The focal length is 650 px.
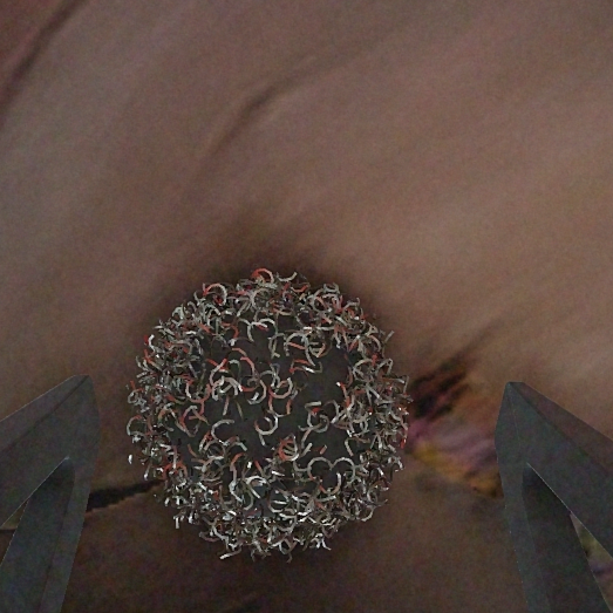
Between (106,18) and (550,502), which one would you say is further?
(106,18)

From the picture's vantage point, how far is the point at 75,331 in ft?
0.475

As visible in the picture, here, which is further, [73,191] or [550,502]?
[73,191]

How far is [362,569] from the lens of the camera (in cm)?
14.9

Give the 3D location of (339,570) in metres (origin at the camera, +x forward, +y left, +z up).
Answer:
(0.149, -0.007, -0.059)

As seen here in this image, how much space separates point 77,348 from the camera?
0.145m

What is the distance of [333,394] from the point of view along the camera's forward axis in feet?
0.394

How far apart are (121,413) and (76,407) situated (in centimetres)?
4.0

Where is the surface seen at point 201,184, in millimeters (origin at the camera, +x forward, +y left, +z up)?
(142, 23, 27)

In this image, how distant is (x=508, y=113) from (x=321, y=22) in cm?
4.5

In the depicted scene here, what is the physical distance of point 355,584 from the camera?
0.149 metres

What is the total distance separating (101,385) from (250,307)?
0.044m

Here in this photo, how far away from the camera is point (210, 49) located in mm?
141

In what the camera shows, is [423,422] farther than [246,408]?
Yes

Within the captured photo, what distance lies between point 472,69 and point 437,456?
85 mm

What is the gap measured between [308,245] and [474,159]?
4.1 centimetres

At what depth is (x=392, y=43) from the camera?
0.141 meters

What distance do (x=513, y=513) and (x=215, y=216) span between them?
0.084 meters

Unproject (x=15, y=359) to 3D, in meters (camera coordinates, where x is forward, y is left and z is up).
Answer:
(0.145, 0.066, -0.012)

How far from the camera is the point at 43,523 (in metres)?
0.102

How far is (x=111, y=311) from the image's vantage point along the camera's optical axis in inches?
5.68
